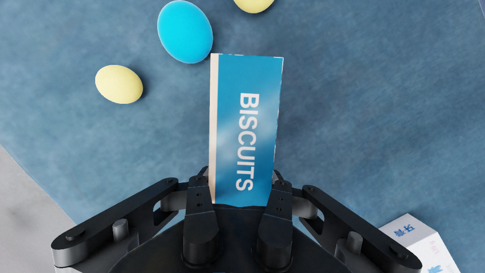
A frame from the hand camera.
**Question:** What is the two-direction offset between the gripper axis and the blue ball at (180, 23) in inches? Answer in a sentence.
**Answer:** To line the gripper up with the blue ball at (180, 23), it should move 2.4in left and 5.9in up.

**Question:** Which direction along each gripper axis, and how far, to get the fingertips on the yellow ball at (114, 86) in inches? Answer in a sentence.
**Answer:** The arm brings its fingertips to the yellow ball at (114, 86) by translating the gripper 5.9in left, 3.6in up and 1.6in forward.

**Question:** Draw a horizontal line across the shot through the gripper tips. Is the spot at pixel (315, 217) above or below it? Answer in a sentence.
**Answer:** The spot at pixel (315, 217) appears below the gripper tips in the shot.

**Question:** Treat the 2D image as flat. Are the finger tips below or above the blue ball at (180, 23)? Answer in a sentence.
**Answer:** The finger tips appear below the blue ball at (180, 23) in the 2D image.

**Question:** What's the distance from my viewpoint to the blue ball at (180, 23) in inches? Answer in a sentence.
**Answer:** The image puts the blue ball at (180, 23) at a depth of 5.9in.

